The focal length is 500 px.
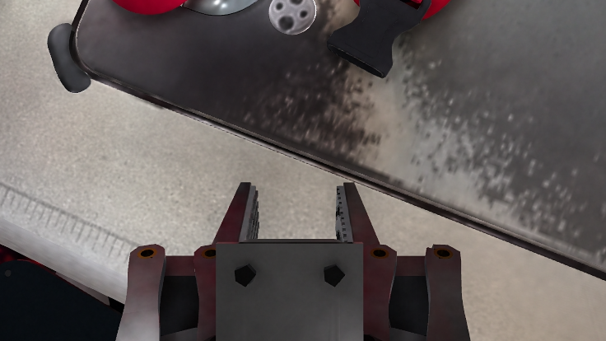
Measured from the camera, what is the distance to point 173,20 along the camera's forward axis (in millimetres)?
277

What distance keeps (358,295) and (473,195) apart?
170 millimetres

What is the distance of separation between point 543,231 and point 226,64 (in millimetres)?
181

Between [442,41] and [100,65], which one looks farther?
[100,65]

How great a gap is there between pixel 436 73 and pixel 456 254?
123 mm

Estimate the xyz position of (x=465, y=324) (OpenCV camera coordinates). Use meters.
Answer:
(0.042, 0.040, 0.129)

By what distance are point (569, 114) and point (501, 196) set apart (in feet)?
0.169

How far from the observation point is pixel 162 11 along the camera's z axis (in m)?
0.275

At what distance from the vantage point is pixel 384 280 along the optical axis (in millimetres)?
146

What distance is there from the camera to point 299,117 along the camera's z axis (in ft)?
0.857

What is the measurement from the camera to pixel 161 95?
273mm

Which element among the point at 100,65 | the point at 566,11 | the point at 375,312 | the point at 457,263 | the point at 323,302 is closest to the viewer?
the point at 323,302

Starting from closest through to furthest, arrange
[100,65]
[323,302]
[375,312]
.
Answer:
[323,302] → [375,312] → [100,65]

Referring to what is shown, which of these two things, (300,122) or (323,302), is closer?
(323,302)

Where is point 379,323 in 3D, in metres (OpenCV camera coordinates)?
(0.020, 0.039, 0.129)

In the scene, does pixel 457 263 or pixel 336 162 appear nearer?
pixel 457 263

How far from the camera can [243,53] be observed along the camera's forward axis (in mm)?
269

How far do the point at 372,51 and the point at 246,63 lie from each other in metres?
0.069

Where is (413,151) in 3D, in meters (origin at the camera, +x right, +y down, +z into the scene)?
(0.055, -0.010, 0.251)

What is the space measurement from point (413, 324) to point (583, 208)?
0.414ft

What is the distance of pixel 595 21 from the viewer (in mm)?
247

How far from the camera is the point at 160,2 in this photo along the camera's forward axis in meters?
0.272

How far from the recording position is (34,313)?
799 mm
